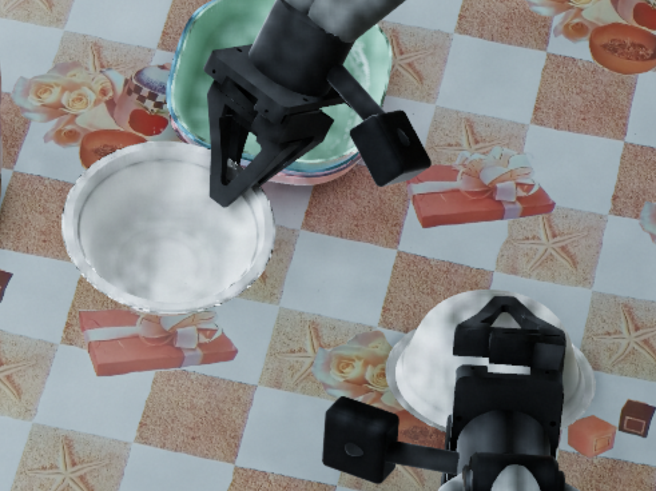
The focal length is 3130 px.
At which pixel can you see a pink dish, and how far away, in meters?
[328,178], 2.134 meters

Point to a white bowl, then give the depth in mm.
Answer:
(146, 263), 2041 mm

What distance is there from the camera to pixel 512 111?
220.2 centimetres

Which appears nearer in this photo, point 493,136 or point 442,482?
point 442,482

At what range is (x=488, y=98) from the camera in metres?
2.208

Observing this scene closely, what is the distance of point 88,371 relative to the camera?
6.756 ft

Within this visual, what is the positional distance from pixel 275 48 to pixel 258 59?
0.016m

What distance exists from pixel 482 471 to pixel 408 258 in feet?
1.180

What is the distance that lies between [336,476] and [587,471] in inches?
6.43

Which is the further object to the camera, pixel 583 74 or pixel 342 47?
pixel 583 74

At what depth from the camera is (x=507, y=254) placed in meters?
2.131

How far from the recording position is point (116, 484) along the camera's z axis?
200.9cm

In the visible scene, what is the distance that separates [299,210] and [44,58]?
0.221m

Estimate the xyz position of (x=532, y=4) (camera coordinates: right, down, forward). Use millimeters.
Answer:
(147, -173, 2248)

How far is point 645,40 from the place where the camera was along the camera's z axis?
2.234 m

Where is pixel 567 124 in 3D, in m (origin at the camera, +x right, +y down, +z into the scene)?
(0.168, -0.085, 2.197)

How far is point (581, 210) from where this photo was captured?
2154mm

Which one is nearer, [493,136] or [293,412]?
[293,412]

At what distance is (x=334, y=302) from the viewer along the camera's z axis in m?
2.100

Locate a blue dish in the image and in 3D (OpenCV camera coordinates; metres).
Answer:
[189,24], at (-0.096, -0.153, 2.178)
